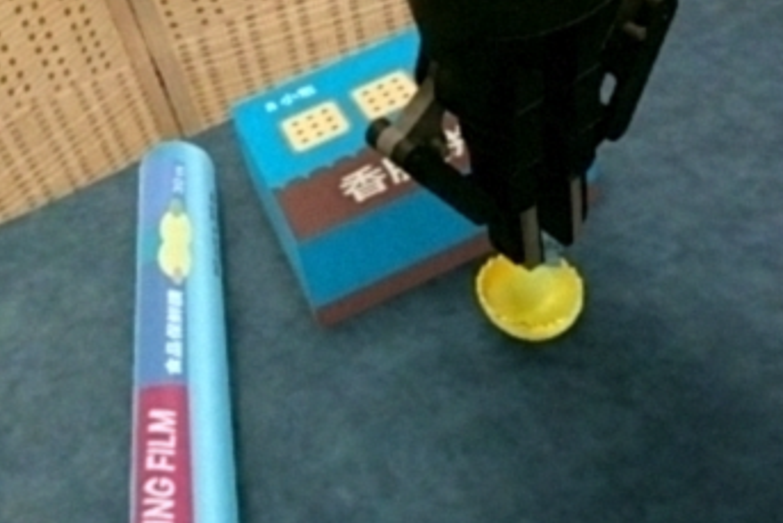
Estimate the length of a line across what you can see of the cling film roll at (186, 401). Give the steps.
Physical span ~ 4.4 cm
Endpoints: (132, 401), (230, 401)
Span in the image = 230 - 132 = 98 px
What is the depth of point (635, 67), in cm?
35.7
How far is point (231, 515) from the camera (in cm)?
37.6
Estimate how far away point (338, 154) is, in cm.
48.7
